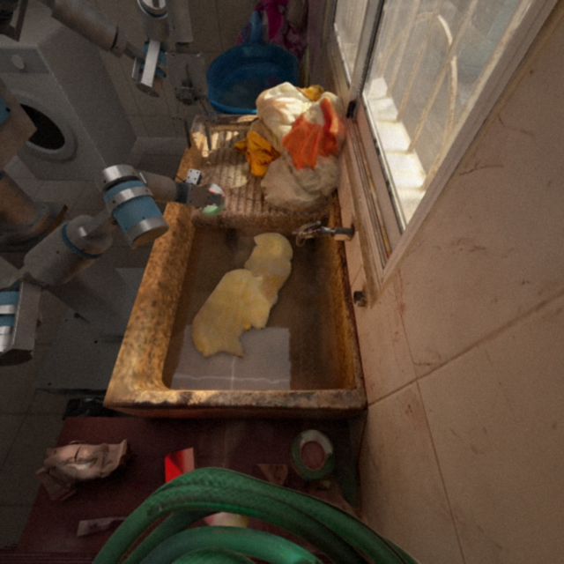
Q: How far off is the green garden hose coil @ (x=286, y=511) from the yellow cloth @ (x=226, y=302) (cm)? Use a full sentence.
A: The distance from the yellow cloth @ (x=226, y=302) to the green garden hose coil @ (x=286, y=511) is 54.8 cm.
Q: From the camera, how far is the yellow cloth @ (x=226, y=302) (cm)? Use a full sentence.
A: From the lens, the yellow cloth @ (x=226, y=302) is about 75.5 cm away.
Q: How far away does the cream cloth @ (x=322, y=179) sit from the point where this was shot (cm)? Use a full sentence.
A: By my estimate, the cream cloth @ (x=322, y=179) is 81.2 cm from the camera.
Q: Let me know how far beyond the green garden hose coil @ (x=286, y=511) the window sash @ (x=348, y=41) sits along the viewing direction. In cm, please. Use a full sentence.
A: The depth of the window sash @ (x=348, y=41) exceeds that of the green garden hose coil @ (x=286, y=511) by 59.9 cm.
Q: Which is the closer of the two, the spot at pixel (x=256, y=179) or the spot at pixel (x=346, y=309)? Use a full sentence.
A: Looking at the spot at pixel (x=256, y=179) and the spot at pixel (x=346, y=309), what sits nearer the lens is the spot at pixel (x=346, y=309).
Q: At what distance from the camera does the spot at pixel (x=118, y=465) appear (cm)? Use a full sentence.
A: The spot at pixel (x=118, y=465) is at a depth of 60.6 cm.
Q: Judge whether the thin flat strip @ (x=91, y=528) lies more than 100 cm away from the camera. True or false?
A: false
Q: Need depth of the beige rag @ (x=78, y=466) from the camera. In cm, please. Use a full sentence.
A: The camera sees the beige rag @ (x=78, y=466) at a depth of 56.5 cm.
